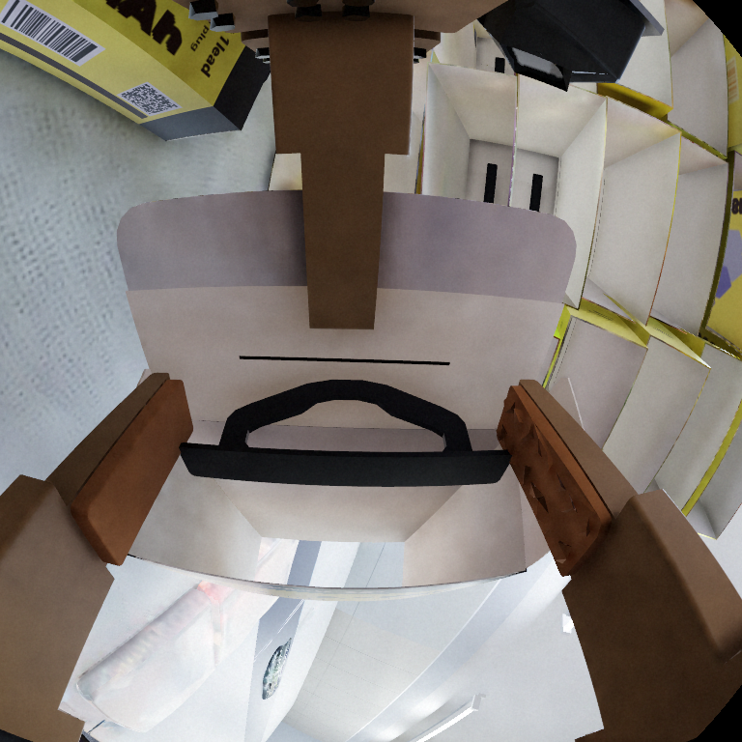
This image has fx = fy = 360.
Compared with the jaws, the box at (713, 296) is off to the right.
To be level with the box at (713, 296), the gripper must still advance 7.8 centimeters.
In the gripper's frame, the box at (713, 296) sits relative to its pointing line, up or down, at 2.3 centimeters up.
